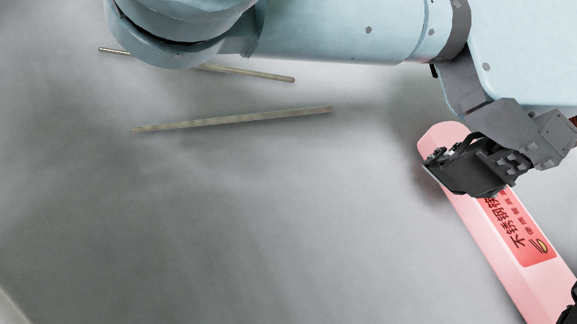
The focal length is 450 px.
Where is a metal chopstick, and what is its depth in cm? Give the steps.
Location: (177, 125)
Endpoints: (130, 130), (334, 108)
Size in the image = sqrt((334 - 130)^2 + (130 - 108)^2) = 205 px
Physical size ≈ 17.9 cm
Depth = focal length * physical size / size in the image = 450 * 17.9 / 205 = 39.3 cm
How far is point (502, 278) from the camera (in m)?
0.332
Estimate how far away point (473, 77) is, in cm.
24.0
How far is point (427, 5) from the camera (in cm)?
23.3
